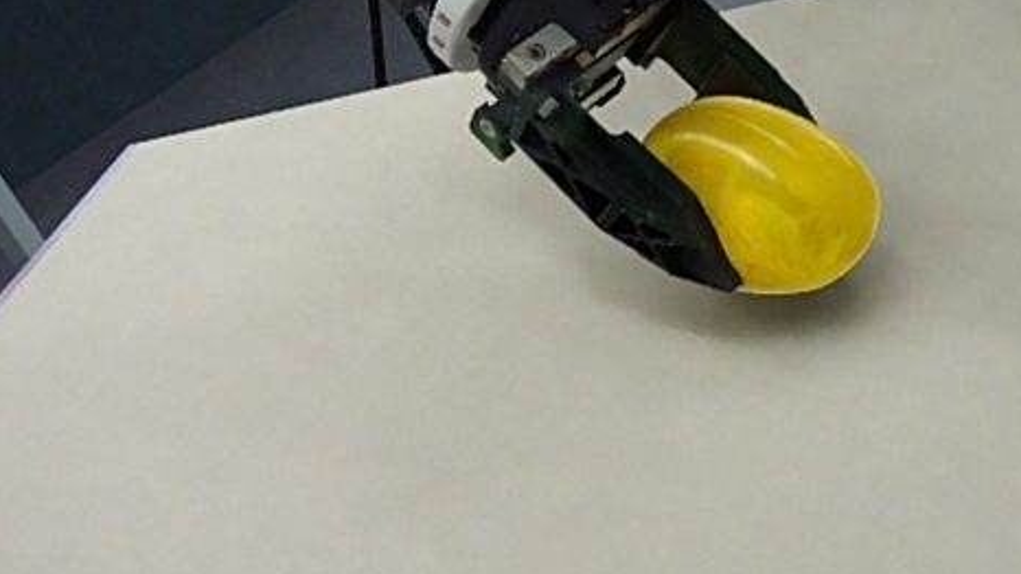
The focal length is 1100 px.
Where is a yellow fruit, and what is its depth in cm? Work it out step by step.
Pixel: (800, 213)
Opposite edges: (715, 96), (834, 278)
Span in the image = sqrt((834 - 715)^2 + (278 - 96)^2) = 217 px
Actual span: about 6.1 cm
Depth = focal length * actual span / span in the image = 1100 * 6.1 / 217 = 30.9 cm
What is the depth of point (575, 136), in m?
0.303
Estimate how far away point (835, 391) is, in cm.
29.1
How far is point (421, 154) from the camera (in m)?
0.487
